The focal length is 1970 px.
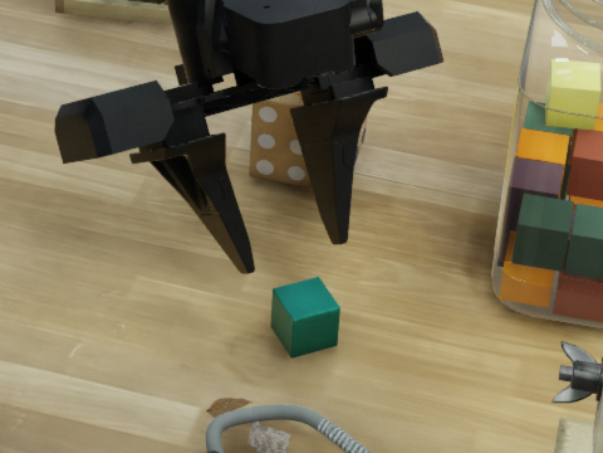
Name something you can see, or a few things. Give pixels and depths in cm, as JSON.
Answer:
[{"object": "small green cube", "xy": [310, 312], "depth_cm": 95.1}]

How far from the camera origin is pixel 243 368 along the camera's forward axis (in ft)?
3.14

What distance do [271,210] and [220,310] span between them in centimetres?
8.5

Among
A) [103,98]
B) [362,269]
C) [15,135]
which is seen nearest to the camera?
[103,98]

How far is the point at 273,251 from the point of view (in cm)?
102.7

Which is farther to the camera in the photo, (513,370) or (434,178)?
(434,178)

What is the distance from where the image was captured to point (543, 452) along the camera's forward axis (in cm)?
92.3

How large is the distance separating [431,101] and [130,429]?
316mm

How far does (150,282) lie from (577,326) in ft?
0.71

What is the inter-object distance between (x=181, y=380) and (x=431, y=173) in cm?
21.5

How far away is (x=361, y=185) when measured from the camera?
1.07 meters

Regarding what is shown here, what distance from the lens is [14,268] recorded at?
1.00 meters

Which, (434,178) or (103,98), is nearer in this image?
(103,98)

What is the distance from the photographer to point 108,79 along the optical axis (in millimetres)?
1139

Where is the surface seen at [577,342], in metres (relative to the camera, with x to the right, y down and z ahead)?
(0.137, 0.058, 0.983)

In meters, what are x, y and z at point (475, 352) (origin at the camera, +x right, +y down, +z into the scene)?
(0.086, 0.062, 0.974)

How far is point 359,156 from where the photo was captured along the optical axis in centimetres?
109.4

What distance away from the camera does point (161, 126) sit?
900 millimetres
